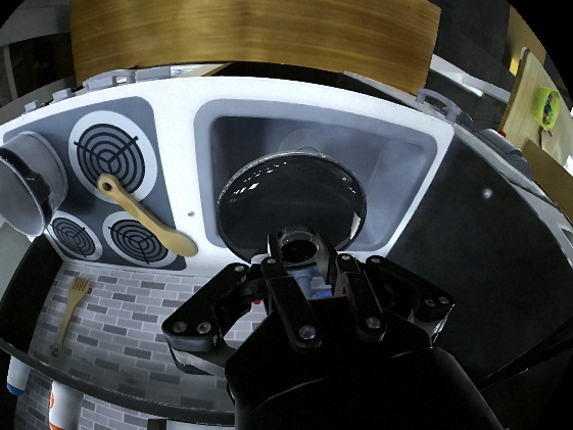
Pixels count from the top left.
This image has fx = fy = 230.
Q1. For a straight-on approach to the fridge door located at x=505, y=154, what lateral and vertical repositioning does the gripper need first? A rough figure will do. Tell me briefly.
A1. Roughly 29 centimeters to the right and 10 centimeters up.

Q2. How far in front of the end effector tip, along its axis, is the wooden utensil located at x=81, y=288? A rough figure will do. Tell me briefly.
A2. 9 centimeters or so.

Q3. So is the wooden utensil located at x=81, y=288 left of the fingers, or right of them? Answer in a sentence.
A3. I'd say left.

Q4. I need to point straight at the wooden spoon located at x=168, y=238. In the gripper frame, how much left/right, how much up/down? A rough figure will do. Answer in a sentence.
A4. The in-plane displacement from the gripper axis to the wooden spoon located at x=168, y=238 amounts to 14 centimeters to the left and 4 centimeters down.

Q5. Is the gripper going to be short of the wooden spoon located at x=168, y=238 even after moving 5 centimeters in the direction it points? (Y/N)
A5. Y

